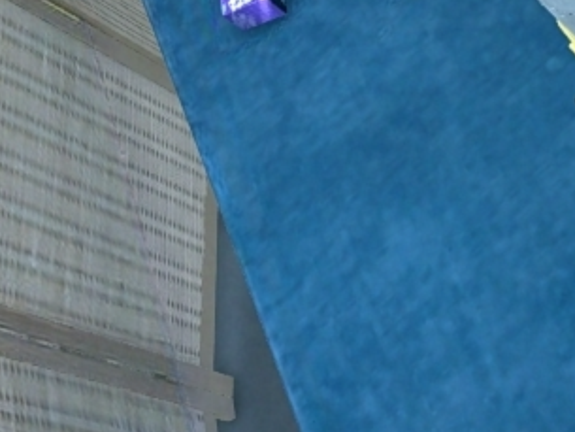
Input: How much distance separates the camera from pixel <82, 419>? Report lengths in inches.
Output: 70.6
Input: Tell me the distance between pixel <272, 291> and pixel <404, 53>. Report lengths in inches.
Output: 9.5
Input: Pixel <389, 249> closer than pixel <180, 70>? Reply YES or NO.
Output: YES
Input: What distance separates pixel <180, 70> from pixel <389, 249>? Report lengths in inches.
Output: 13.0
